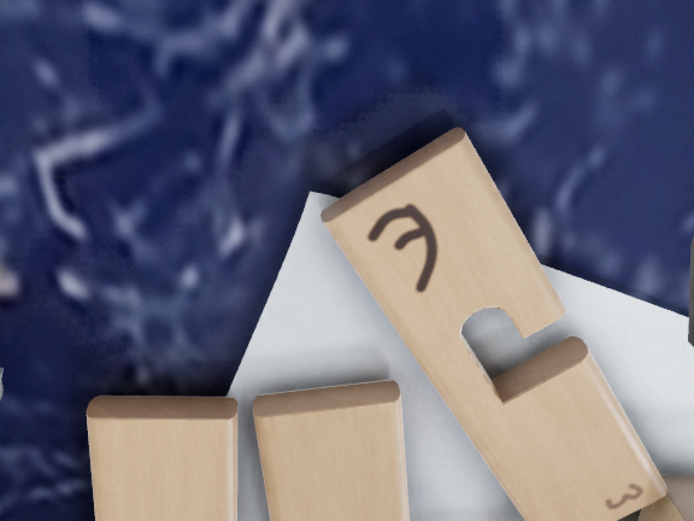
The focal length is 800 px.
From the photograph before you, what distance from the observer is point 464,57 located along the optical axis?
0.461ft

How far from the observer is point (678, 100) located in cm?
14.7

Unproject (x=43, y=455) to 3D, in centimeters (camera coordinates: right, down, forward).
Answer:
(-6.4, 4.1, 16.6)

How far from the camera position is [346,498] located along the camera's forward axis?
0.161 metres

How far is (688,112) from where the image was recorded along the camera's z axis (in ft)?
0.486

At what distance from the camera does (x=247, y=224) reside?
0.490 ft

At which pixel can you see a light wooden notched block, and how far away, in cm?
(537, 413), 15.7 cm

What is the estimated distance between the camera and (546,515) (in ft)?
0.549

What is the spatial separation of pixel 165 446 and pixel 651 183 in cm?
10.6

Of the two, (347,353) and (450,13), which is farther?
(347,353)

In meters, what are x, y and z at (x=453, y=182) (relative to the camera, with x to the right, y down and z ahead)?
(0.018, -0.013, 0.137)

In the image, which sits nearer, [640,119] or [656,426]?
[640,119]

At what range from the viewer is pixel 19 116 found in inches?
5.42

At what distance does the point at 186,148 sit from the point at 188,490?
0.068 m

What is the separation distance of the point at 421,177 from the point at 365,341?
0.039m

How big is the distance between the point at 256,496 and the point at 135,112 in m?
0.085

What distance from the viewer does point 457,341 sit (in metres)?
0.149
